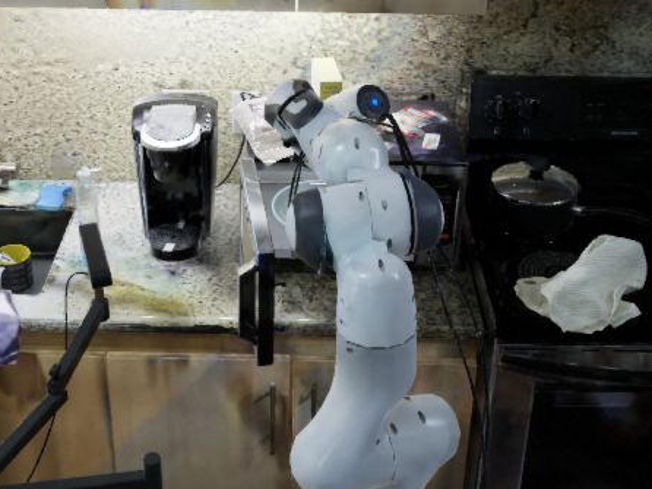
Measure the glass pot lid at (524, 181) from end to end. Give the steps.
Actual size: about 20.2 cm
Edges: (491, 181), (578, 181)
Size in pixels = 578 - 491 = 87 px
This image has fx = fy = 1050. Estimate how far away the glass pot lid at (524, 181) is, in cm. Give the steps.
Distance from the camera = focal length * actual size / size in pixels = 1050 * 20.2 / 87 = 243.8 cm
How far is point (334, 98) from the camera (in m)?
1.897
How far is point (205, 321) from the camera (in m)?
2.207
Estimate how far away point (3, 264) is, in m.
2.482
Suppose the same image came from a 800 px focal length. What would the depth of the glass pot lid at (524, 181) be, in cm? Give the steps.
Distance from the camera = focal length * actual size / size in pixels = 800 * 20.2 / 87 = 185.7 cm
